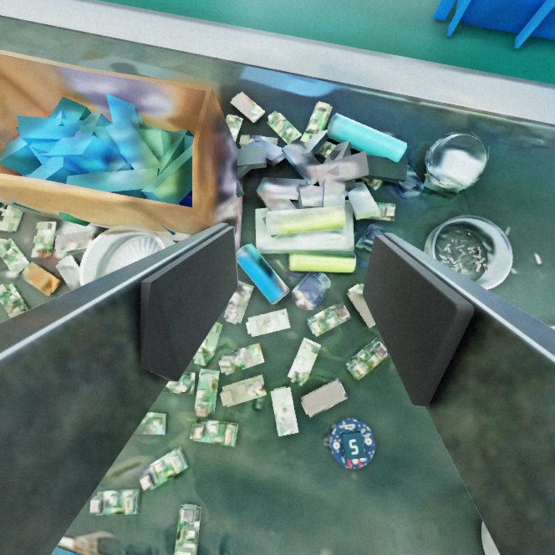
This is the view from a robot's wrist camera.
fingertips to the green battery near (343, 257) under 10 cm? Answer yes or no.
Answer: yes
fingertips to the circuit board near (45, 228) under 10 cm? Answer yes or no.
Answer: no
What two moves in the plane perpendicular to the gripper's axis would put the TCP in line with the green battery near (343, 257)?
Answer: 3.0 cm to the right, 2.0 cm down
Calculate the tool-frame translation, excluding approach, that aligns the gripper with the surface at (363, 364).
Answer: 4.7 cm to the right, 9.4 cm down
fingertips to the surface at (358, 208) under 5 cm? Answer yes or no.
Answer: no
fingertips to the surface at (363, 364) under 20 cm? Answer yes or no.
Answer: yes
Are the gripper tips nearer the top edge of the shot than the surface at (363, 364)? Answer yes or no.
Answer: yes
